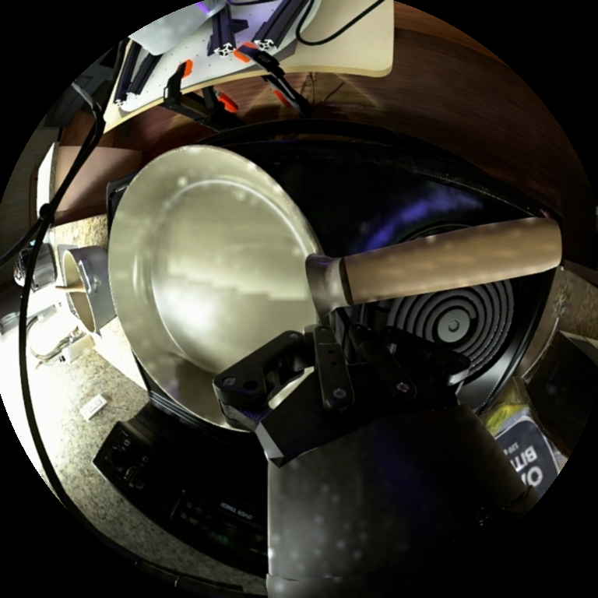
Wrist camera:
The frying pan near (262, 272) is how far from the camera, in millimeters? 191 millimeters
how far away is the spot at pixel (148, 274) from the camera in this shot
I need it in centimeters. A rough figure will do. 25 centimeters
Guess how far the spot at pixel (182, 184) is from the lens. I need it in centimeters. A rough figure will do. 18 centimeters
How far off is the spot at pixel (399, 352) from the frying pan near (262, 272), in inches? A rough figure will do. 5 inches
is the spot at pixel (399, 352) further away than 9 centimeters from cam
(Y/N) Y
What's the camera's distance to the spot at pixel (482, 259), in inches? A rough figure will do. 3 inches
